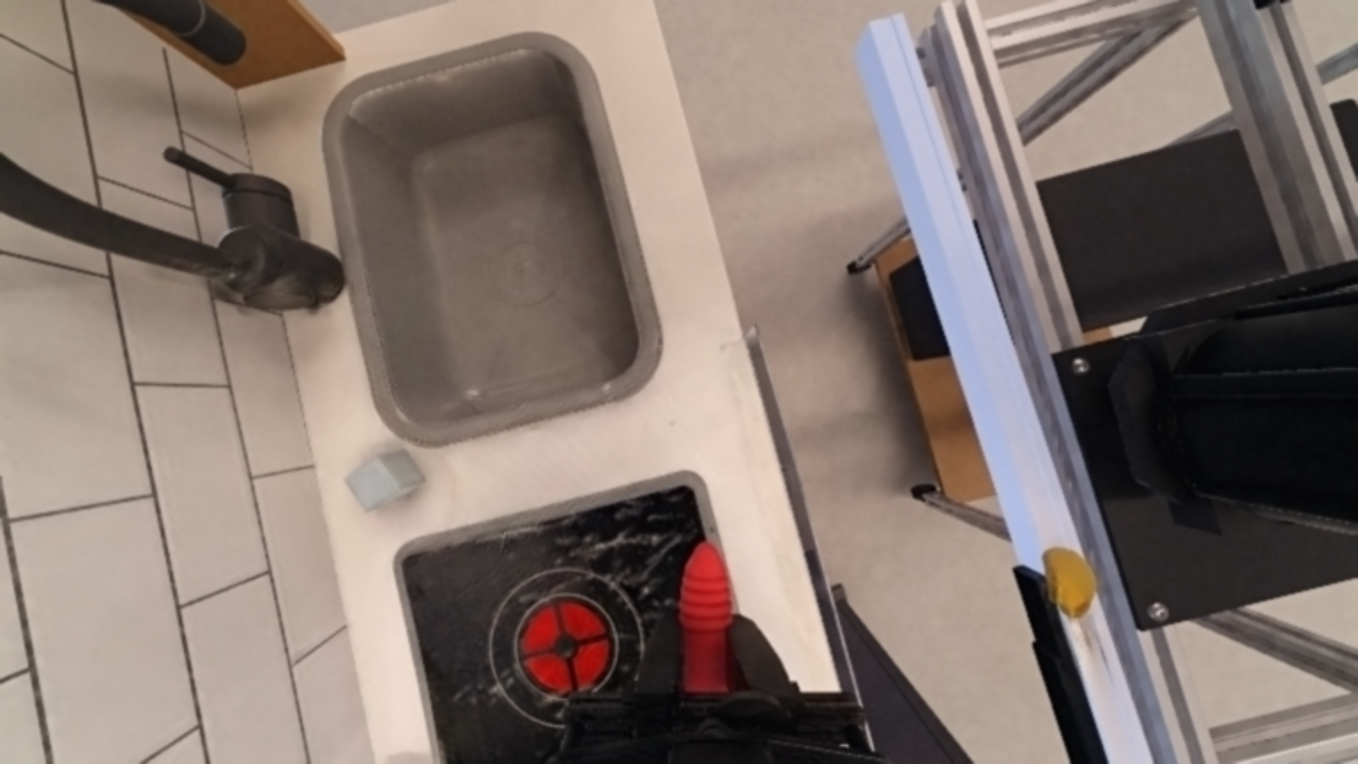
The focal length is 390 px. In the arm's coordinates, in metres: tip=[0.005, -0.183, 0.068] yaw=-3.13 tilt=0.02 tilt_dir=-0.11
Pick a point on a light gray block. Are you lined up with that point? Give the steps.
Light gray block: pixel (384, 471)
Where the gripper would land: (700, 581)
Offset right in the picture ~ -0.176 m
Offset up in the picture ~ 0.067 m
Picture right, in the arm's axes = (cos(yaw), sin(yaw)) = (cos(-3.13), sin(-3.13)) = (-1.000, -0.012)
Picture up, in the arm's axes = (-sin(yaw), cos(yaw)) = (0.012, -1.000)
Move = offset right * picture right + offset up * picture up = -0.176 * (-1.000, -0.012) + 0.067 * (0.012, -1.000) = (0.177, -0.065) m
New position = tip + move = (0.005, -0.183) + (0.177, -0.065) = (0.182, -0.248) m
Length of the move = sqrt(0.177**2 + (-0.065)**2) = 0.189 m
Lined up (within 0.02 m)? 0.189 >= 0.02, so no
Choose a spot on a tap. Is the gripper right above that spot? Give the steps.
Tap: pixel (253, 181)
Where the gripper would land: (700, 581)
Offset right in the picture ~ -0.246 m
Offset up in the picture ~ 0.227 m
Picture right, in the arm's axes = (cos(yaw), sin(yaw)) = (cos(-3.13), sin(-3.13)) = (-1.000, -0.012)
Picture up, in the arm's axes = (-sin(yaw), cos(yaw)) = (0.012, -1.000)
Move = offset right * picture right + offset up * picture up = -0.246 * (-1.000, -0.012) + 0.227 * (0.012, -1.000) = (0.249, -0.224) m
New position = tip + move = (0.005, -0.183) + (0.249, -0.224) = (0.254, -0.407) m
Length of the move = sqrt(0.249**2 + (-0.224)**2) = 0.335 m
Lined up (within 0.02 m)? 0.335 >= 0.02, so no
